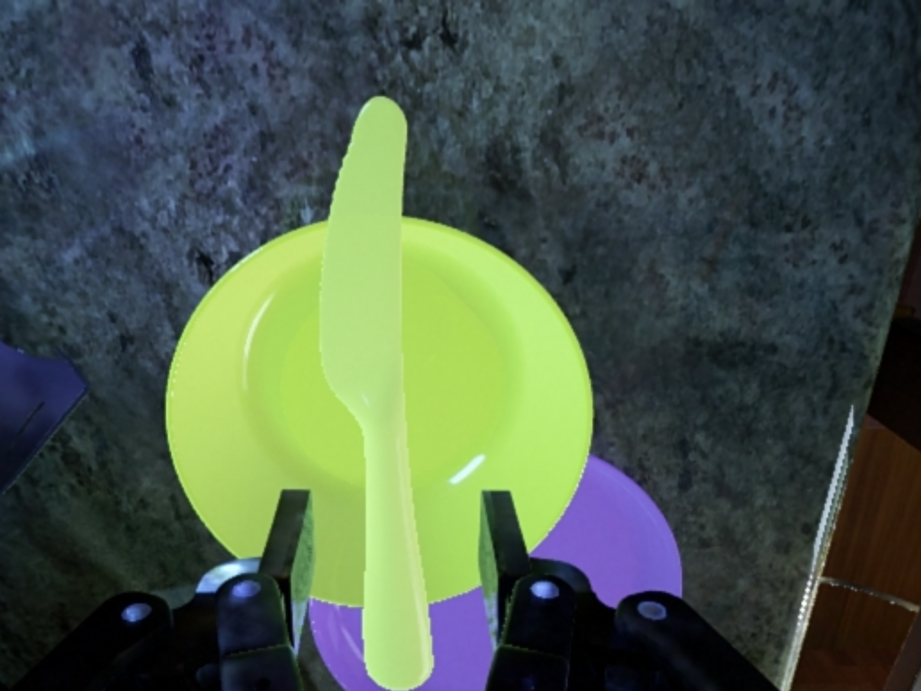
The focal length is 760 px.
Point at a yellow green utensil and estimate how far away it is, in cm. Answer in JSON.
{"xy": [359, 231], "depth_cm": 18.7}
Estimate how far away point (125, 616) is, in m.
0.135
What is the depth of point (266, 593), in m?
0.141
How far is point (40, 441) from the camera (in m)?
0.354
